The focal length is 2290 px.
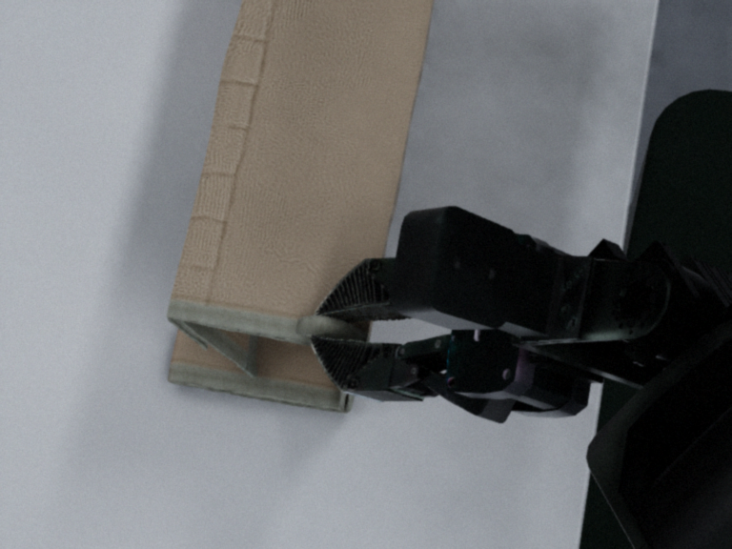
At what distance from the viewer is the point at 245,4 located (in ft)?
4.326

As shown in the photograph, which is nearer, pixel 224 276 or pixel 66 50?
pixel 224 276

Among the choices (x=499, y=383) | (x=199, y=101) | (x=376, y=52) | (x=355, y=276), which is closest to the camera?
(x=499, y=383)

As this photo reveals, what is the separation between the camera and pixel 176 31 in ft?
4.716

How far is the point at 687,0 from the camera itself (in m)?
2.339

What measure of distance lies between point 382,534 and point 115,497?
0.155 metres

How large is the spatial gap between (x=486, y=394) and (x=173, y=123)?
0.391 meters

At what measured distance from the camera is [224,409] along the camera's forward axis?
4.402ft

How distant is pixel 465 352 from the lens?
1.114 m

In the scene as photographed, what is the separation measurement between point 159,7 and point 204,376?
255 mm

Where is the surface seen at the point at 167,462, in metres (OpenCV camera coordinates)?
(-0.115, 0.109, 1.329)

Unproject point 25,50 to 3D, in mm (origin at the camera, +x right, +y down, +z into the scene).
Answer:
(-213, -140, 1432)

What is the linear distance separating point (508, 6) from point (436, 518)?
33.9 cm

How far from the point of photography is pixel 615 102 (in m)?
1.421

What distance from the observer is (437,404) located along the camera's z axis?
1344 millimetres

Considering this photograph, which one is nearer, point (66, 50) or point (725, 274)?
point (725, 274)

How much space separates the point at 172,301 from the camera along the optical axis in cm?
124.7

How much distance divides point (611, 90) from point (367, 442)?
27.6 cm

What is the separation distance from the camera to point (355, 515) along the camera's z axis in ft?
4.324

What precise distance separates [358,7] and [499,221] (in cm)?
16.6

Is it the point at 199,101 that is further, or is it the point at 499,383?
the point at 199,101

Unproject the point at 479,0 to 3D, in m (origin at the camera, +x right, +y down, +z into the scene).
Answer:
(0.072, -0.173, 1.448)

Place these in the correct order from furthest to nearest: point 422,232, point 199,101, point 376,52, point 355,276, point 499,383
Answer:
point 199,101
point 376,52
point 355,276
point 499,383
point 422,232
